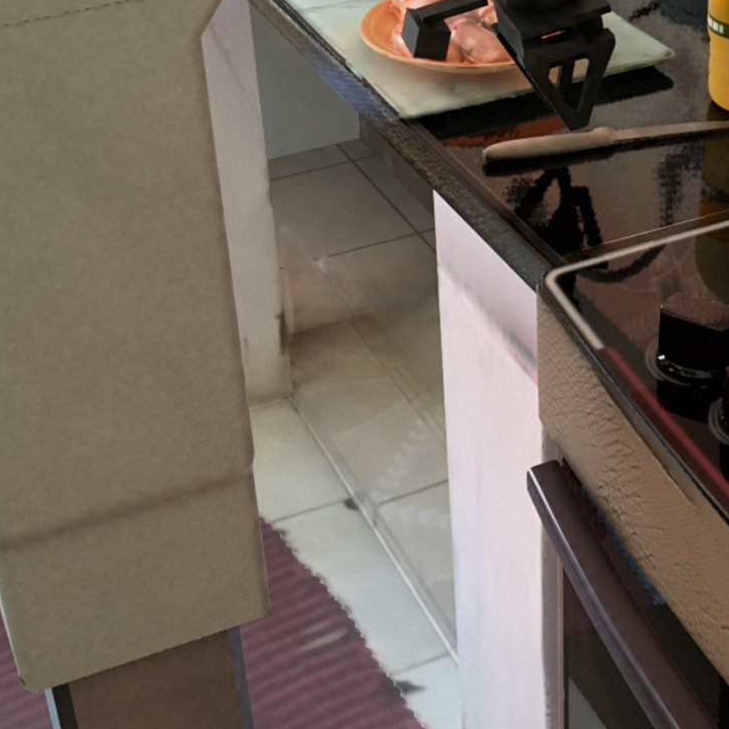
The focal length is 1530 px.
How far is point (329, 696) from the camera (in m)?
1.83
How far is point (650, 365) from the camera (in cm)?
85.8
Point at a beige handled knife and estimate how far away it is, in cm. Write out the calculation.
Location: (611, 136)
Opposite edges: (481, 154), (715, 121)
Apparent span = √((715 - 481)² + (154 - 121)²) = 236 px
Actual span ≈ 18.4 cm
Depth = focal length × actual span / apparent span = 1530 × 18.4 / 236 = 119.3 cm
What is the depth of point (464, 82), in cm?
123.4
